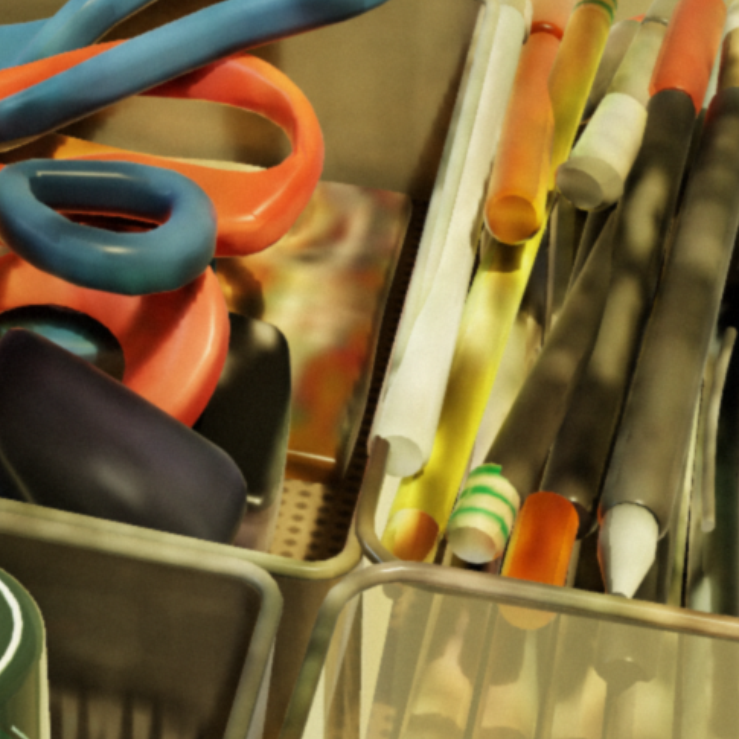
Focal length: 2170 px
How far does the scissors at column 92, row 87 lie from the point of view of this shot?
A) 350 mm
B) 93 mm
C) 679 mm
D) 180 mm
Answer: A)
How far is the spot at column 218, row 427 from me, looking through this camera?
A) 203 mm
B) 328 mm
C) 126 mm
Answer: B)
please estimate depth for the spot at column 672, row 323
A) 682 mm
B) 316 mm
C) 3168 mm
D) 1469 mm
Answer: B)
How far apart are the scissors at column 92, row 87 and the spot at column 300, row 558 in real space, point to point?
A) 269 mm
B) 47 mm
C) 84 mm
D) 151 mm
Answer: C)
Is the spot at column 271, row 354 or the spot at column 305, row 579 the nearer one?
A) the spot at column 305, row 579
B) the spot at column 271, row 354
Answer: A)
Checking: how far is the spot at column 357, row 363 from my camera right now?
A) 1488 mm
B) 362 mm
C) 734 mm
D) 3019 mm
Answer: B)
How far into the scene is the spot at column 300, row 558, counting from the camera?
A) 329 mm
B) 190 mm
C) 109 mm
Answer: A)
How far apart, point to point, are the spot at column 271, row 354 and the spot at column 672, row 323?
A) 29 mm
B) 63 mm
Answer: B)
